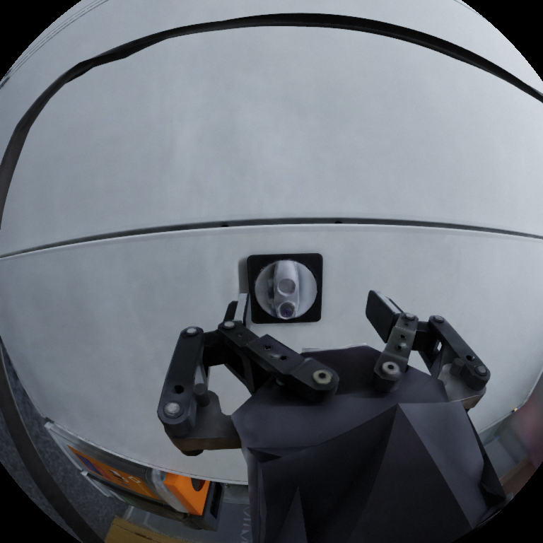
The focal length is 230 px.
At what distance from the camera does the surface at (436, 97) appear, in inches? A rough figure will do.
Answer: 9 inches
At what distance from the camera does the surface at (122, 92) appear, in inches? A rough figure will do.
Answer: 9 inches
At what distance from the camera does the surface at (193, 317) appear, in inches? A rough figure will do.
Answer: 11 inches
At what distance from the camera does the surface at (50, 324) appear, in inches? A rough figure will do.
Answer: 12 inches
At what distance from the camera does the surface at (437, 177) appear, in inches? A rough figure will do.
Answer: 10 inches
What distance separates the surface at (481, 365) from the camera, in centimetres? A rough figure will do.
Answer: 7 centimetres
